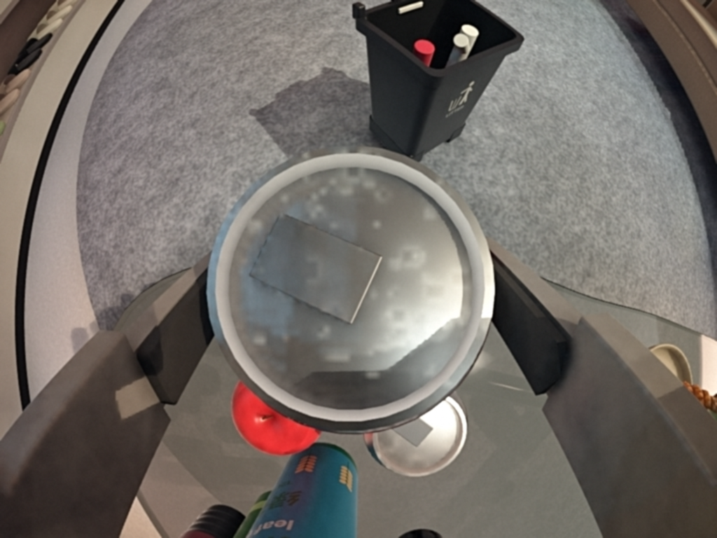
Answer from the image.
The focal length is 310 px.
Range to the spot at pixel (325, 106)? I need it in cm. Approximately 73.8cm.
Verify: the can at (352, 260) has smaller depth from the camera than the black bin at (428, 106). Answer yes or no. Yes.
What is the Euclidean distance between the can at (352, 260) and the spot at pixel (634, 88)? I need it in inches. Approximately 61.3in.
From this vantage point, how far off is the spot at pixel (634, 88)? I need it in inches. Approximately 30.9in.
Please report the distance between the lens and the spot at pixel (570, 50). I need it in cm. Approximately 80.3cm.
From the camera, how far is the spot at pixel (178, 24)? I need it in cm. Approximately 83.3cm.
